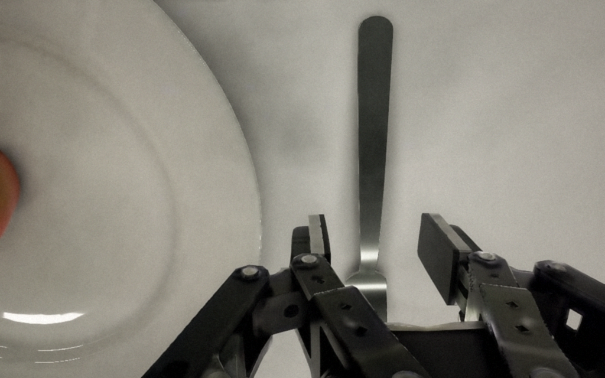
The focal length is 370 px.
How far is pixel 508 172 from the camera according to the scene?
194 mm

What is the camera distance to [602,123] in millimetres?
187

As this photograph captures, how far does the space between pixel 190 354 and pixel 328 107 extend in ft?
0.430

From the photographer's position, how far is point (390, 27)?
168 mm

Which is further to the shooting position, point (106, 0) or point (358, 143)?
point (358, 143)

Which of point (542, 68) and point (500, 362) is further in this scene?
point (542, 68)

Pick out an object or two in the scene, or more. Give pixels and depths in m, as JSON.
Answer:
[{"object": "silver fork", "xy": [372, 108], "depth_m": 0.177}]

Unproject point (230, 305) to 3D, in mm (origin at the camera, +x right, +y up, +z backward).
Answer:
(-19, -31, -98)

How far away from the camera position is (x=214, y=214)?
0.172 m

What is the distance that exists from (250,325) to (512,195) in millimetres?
159

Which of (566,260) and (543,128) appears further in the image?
(566,260)

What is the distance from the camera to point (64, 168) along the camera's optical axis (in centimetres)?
17.7

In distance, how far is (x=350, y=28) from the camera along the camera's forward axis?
17.0 centimetres

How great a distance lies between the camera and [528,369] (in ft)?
0.224

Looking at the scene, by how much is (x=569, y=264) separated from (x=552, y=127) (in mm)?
83

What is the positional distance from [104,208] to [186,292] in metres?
0.059

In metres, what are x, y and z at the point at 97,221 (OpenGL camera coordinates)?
(-0.103, -0.016, -0.186)

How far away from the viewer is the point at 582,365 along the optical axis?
104 mm
